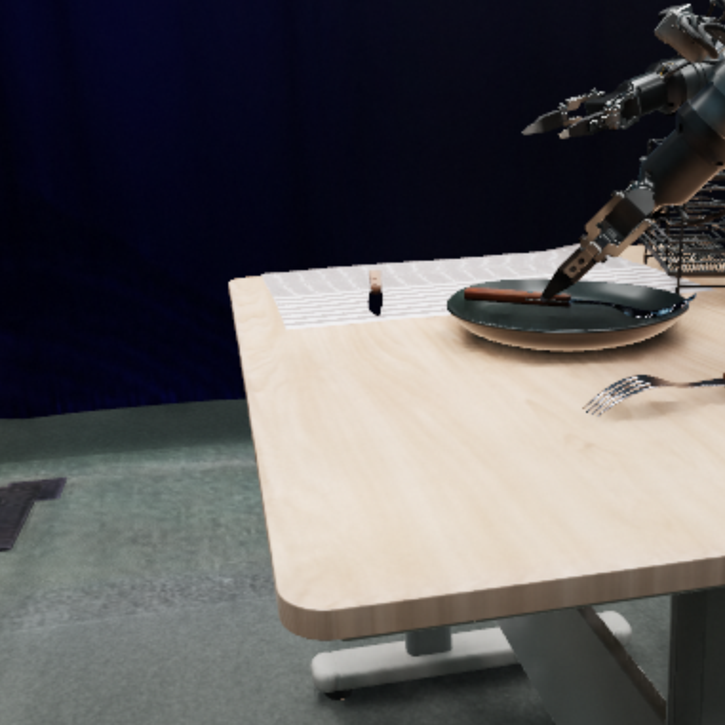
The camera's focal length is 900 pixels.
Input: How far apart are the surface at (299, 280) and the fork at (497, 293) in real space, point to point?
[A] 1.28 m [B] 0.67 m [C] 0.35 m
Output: C
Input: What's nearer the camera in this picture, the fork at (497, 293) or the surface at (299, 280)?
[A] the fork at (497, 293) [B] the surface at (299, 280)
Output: A
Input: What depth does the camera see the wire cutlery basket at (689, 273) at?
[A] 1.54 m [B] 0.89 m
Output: B
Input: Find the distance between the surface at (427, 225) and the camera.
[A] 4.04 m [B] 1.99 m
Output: B
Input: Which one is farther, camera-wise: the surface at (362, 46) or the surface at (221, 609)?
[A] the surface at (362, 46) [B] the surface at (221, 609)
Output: A
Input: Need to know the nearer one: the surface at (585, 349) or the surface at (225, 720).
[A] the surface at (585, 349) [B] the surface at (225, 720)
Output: A
